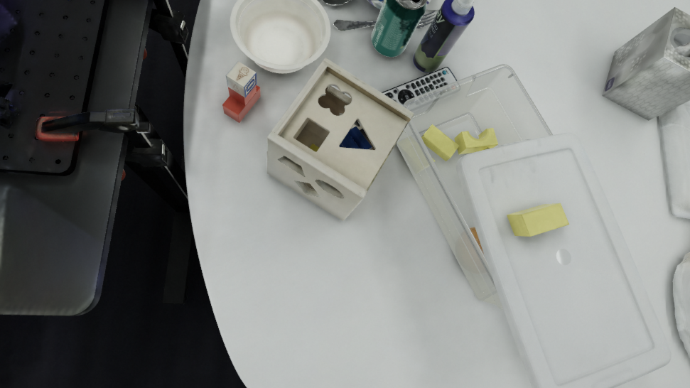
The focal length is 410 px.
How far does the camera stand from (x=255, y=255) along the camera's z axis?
60.3 centimetres

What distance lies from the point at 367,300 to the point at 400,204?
161 millimetres

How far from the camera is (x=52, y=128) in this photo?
0.43 meters

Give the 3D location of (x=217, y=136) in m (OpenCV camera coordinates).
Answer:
(-0.198, -0.089, 0.639)

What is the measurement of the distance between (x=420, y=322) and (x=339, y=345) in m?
0.13

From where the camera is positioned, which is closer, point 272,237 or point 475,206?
point 475,206

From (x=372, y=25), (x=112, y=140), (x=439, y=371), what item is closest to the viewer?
(x=112, y=140)

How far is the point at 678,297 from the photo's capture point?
693 millimetres

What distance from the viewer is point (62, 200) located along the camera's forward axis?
444mm

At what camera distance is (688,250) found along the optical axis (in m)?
0.74

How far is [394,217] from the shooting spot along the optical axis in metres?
0.66

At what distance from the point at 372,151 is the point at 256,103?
239 mm

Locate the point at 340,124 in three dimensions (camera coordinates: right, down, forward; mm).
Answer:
(-6, -91, 539)

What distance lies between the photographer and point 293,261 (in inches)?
24.04

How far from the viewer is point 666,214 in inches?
29.65

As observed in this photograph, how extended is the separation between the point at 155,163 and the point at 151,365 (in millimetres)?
905

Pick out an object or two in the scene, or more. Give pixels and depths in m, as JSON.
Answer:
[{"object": "white bowl", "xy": [296, 25], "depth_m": 0.706}, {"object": "wooden shape sorter box", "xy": [325, 115], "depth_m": 0.538}, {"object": "purple spray bottle", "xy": [445, 21], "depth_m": 0.616}, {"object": "green soda can", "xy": [408, 8], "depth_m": 0.620}, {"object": "white bin lid", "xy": [556, 278], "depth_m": 0.540}, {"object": "grey tissue box", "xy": [659, 65], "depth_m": 0.689}]

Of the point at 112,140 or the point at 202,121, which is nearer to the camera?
the point at 112,140
